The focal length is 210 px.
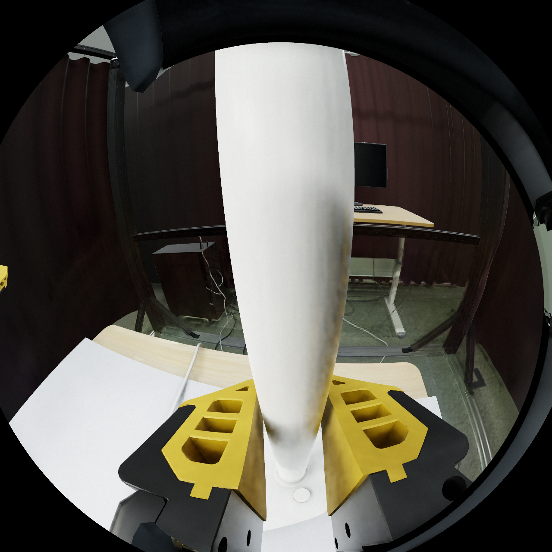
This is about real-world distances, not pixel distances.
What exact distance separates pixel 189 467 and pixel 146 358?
46.1cm

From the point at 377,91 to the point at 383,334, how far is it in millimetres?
1868

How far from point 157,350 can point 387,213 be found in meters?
1.231

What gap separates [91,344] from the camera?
373mm

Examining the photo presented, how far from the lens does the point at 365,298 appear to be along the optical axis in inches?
63.97

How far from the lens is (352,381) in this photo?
7.1cm

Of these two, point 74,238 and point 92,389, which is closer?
point 92,389

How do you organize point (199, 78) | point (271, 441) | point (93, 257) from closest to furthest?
point (271, 441)
point (93, 257)
point (199, 78)

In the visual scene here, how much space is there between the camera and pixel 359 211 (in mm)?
1049

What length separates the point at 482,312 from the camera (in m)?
0.718

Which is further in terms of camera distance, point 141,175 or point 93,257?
point 141,175

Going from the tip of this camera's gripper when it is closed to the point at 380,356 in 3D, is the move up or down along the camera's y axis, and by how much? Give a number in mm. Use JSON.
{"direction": "down", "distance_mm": 415}

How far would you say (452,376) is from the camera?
2.614 ft

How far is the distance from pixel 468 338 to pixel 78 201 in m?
2.180

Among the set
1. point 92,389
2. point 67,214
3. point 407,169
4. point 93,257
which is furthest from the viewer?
point 407,169

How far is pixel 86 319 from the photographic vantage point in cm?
79.4

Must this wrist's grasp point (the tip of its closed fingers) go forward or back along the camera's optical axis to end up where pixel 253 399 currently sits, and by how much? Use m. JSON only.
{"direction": "back", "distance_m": 0.023}

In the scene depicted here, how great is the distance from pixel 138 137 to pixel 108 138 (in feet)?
1.947

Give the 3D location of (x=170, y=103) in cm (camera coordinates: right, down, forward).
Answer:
(-78.0, -127.4, 104.6)

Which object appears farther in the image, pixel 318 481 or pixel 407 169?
pixel 407 169

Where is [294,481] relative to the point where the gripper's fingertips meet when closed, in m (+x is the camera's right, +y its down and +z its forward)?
(0.008, 0.112, 0.022)

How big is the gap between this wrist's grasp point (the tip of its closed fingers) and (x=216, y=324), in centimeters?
146.9

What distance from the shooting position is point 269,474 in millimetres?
122

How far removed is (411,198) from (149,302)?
2.147 metres

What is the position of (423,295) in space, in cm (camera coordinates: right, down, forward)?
(130.9, 17.1, 154.9)

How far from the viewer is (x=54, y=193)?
54.4cm

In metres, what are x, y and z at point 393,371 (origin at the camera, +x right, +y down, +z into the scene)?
(0.214, 0.174, 0.315)
